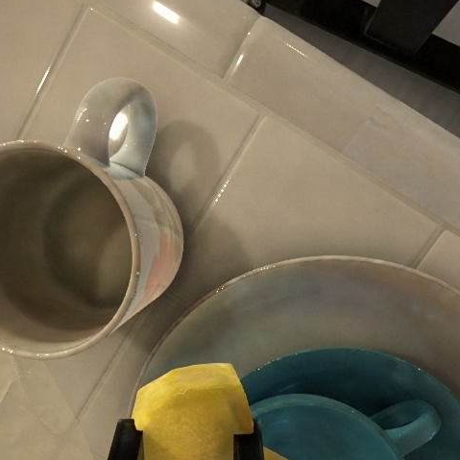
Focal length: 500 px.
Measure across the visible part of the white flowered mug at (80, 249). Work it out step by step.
Real size ≈ 7.7 cm
Edges: (16, 141), (123, 323)
Size in pixels = √((123 - 16)² + (323 - 141)²) = 211 px
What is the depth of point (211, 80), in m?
0.263
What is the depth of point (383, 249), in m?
0.266
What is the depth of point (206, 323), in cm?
26.5
